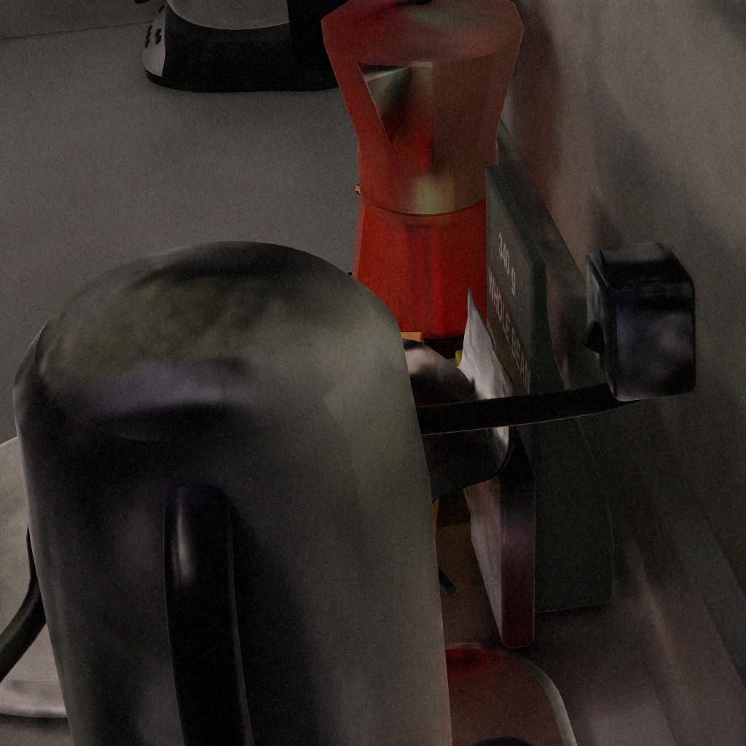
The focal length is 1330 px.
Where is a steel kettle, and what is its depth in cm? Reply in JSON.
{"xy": [259, 436], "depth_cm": 36.9}
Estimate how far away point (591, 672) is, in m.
0.623
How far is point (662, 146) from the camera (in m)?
0.546
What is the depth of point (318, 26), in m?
1.130
